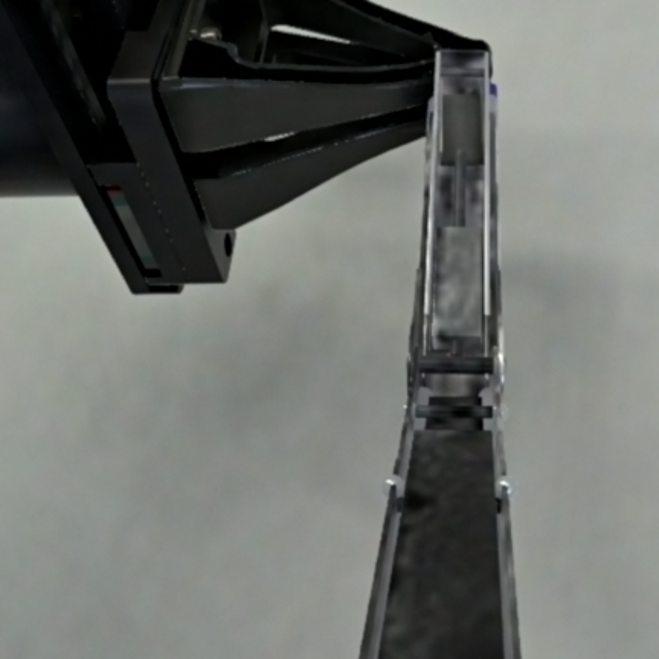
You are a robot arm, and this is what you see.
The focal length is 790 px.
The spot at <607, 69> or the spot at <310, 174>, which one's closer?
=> spot at <310, 174>
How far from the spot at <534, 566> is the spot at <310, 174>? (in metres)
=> 0.113
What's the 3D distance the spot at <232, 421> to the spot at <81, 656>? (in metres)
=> 0.090
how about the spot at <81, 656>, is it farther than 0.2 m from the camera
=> yes
